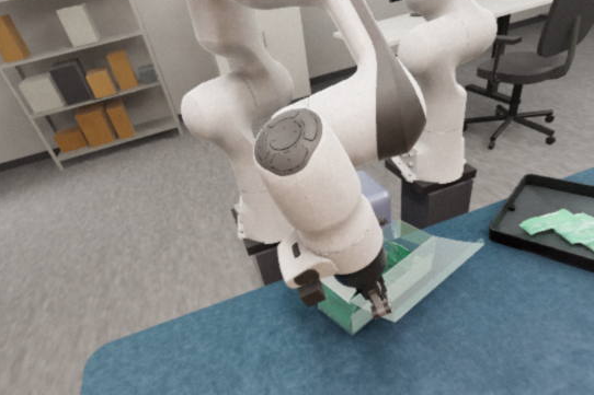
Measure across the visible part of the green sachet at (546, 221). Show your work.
True span ≈ 11.6 cm
Endpoints: (523, 228), (573, 214)
Apparent span = √((573 - 523)² + (228 - 214)²) = 52 px
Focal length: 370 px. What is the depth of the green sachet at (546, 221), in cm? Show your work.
Distance = focal length · true span / apparent span = 370 · 11.6 / 52 = 82.5 cm
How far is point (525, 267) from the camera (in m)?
0.751
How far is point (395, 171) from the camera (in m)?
1.110
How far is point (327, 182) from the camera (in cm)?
32.8
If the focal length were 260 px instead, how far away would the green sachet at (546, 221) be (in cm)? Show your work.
Distance = focal length · true span / apparent span = 260 · 11.6 / 52 = 58.0 cm
